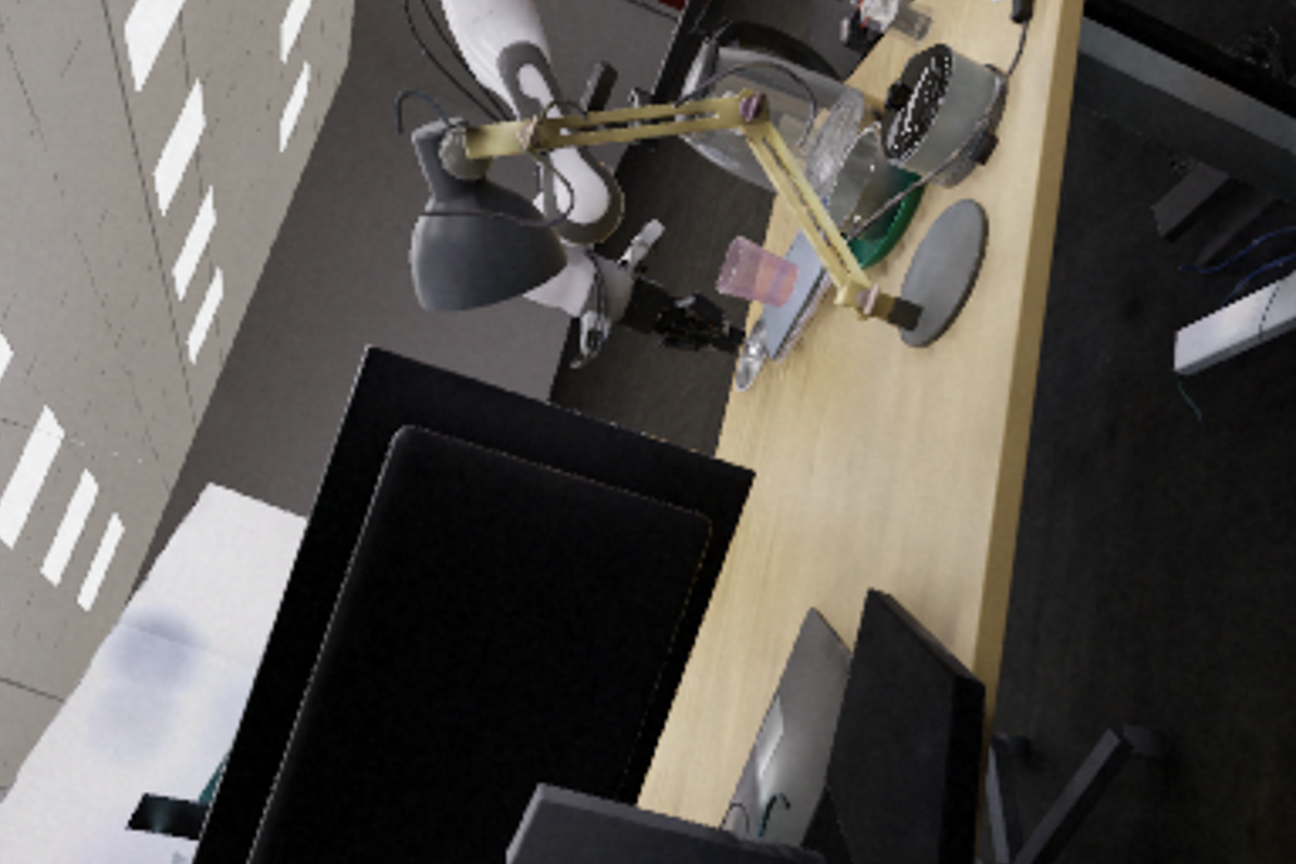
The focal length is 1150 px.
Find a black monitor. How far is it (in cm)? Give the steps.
Position in the image: (565, 639)
Endpoints: (267, 635), (819, 819)
Size in the image = √((819 - 267)² + (819 - 635)²) = 582 px
Physical size ≈ 48.9 cm
Distance from the camera = focal length × physical size / size in the image = 1150 × 48.9 / 582 = 96.6 cm
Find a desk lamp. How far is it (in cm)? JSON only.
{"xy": [484, 261], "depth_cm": 103.0}
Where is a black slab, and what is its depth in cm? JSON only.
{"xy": [916, 835], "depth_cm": 77.6}
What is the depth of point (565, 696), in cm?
97.6
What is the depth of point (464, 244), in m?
1.03
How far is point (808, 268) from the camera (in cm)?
142.5
